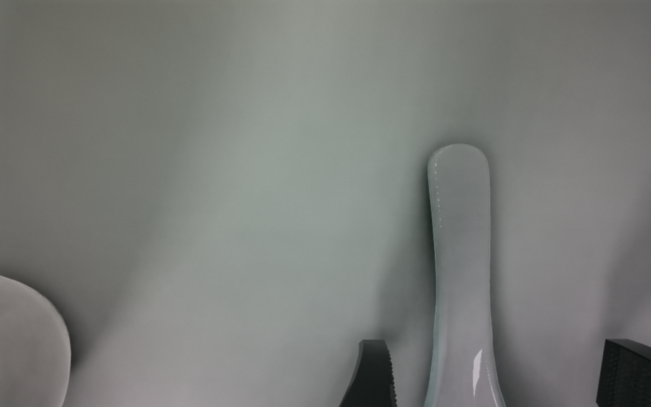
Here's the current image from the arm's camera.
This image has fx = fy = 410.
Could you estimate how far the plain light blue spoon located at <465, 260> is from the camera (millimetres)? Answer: 112 mm
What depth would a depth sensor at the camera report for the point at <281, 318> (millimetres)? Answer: 125 mm
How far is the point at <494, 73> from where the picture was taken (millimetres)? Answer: 115 mm
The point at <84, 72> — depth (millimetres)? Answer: 115 mm
